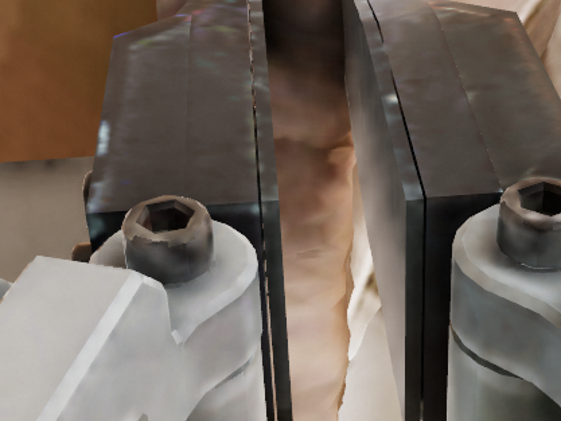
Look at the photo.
camera-to-point (406, 136) distance	3 inches
point (456, 78) camera range	3 inches
more distant of point (285, 393) / point (293, 299)	point (293, 299)
